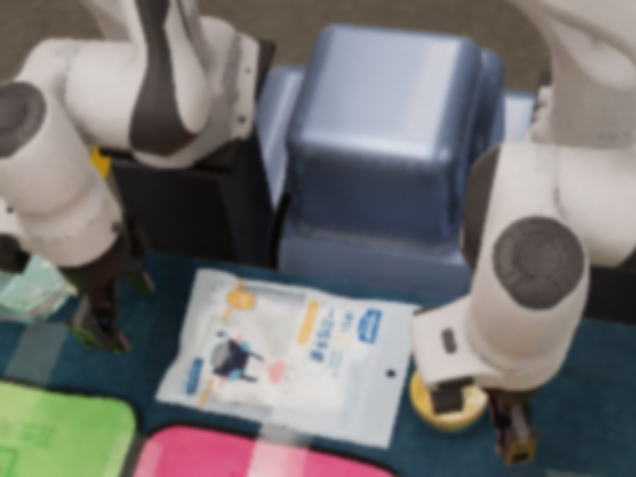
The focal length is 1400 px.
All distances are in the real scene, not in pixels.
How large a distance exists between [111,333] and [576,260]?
51.3 centimetres

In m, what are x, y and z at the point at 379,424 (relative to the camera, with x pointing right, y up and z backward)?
(0.063, -0.191, -1.460)

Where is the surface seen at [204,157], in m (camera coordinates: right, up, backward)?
(-0.135, 0.096, -1.669)

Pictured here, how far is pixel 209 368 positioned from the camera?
149.5 cm

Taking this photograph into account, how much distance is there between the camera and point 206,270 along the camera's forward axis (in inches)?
61.99

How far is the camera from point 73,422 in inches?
58.77

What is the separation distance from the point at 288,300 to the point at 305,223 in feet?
0.833

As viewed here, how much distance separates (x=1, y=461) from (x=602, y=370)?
2.078ft

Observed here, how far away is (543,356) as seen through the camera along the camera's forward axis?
1162mm

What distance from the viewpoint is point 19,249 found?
4.307 feet

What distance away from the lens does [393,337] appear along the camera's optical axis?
151.4 cm

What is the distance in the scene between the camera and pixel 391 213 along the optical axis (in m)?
1.719

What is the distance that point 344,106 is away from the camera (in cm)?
167.0

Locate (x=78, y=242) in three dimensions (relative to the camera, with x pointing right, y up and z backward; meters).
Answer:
(-0.218, -0.003, -1.266)

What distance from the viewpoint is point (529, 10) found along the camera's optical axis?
1.353m

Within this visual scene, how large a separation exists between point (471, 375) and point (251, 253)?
2.340 feet
